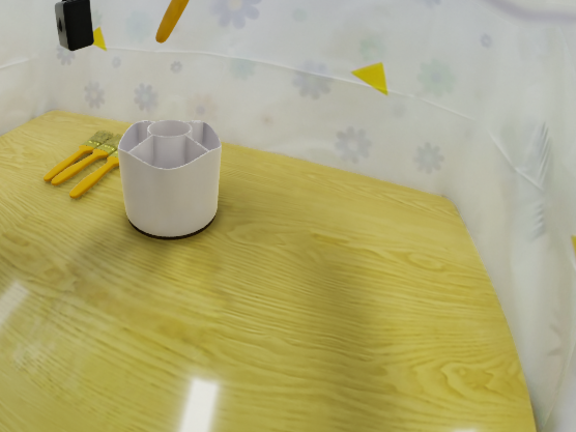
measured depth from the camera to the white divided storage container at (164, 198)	29.1 cm
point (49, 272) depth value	24.4 cm
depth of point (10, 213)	28.4 cm
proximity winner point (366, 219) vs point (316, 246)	point (316, 246)
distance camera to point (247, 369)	23.0 cm
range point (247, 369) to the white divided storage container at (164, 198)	18.7 cm
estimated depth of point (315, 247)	37.2 cm
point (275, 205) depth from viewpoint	42.5 cm
